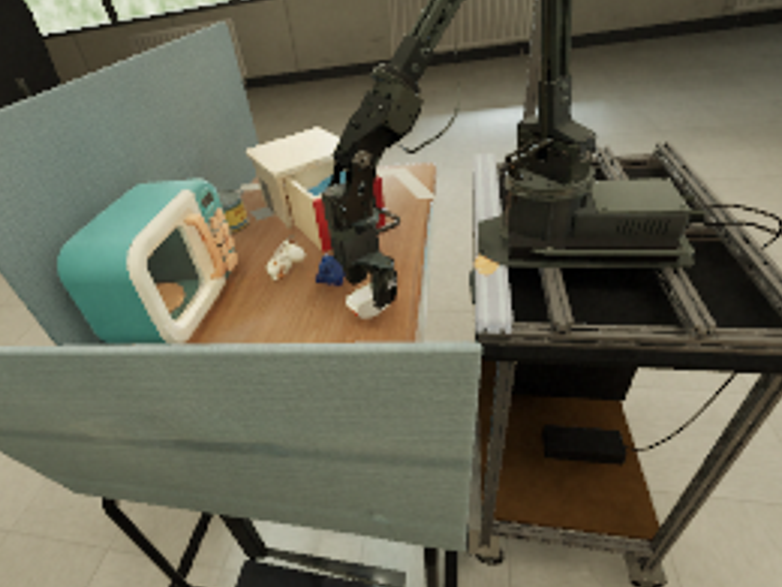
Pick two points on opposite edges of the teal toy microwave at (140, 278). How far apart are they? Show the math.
Physical size ≈ 22.5 cm
Edges: (87, 322), (222, 213)
Size in the image = √((222 − 87)² + (322 − 213)²) = 174 px
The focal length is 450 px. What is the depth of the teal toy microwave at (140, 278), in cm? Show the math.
Depth = focal length × physical size ÷ size in the image = 450 × 22.5 ÷ 174 = 58.2 cm
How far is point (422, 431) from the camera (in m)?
0.382
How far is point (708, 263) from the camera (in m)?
0.585
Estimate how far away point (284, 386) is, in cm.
35.3
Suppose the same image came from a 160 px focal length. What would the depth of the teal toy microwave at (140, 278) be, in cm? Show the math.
Depth = focal length × physical size ÷ size in the image = 160 × 22.5 ÷ 174 = 20.7 cm
